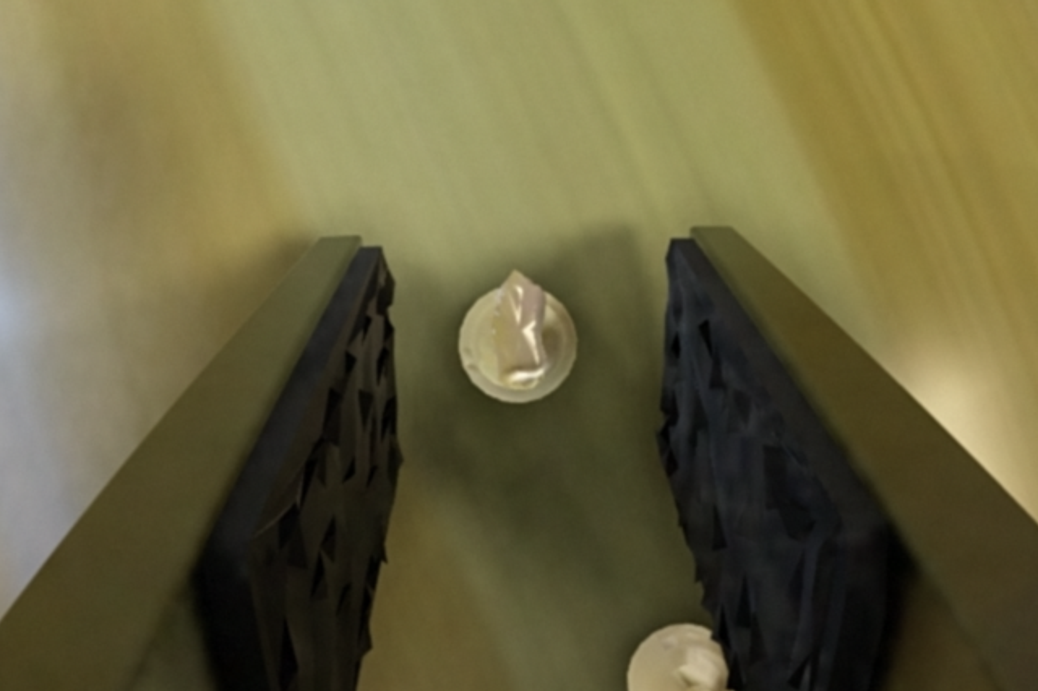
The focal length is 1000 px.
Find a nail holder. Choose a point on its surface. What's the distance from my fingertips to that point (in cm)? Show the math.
Where the fingertips would meet: at (529, 354), depth ≈ 9.2 cm
Nail holder: at (497, 349), depth ≈ 8.1 cm
Forward = object depth - fingertip depth = 8.1 - 9.2 = -1.1 cm
Right of the fingertips ≈ -0.2 cm
Down from the fingertips ≈ 0.0 cm
Distance = √(forward² + right² + down²) = √((-1.1)² + (-0.2)² + 0.0²) = 1.1 cm
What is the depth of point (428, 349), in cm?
10.4
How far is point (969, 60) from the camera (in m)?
0.104
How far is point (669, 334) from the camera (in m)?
0.088
